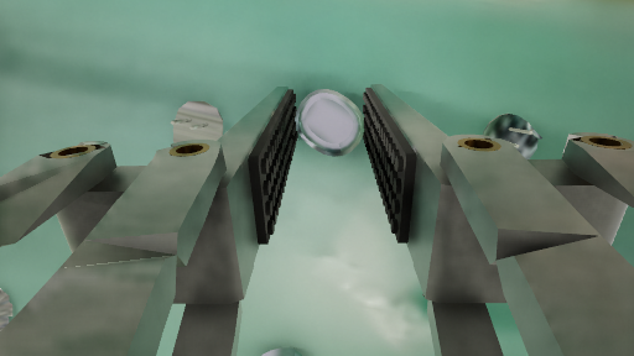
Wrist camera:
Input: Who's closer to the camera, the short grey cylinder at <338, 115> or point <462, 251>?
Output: point <462, 251>
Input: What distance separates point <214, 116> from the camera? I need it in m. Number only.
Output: 0.146
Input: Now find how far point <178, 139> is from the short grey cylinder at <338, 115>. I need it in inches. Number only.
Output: 2.8
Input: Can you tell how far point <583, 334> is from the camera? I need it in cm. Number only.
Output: 2.0
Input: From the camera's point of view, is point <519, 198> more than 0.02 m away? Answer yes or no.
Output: Yes
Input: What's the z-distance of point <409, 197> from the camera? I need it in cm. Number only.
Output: 6.6
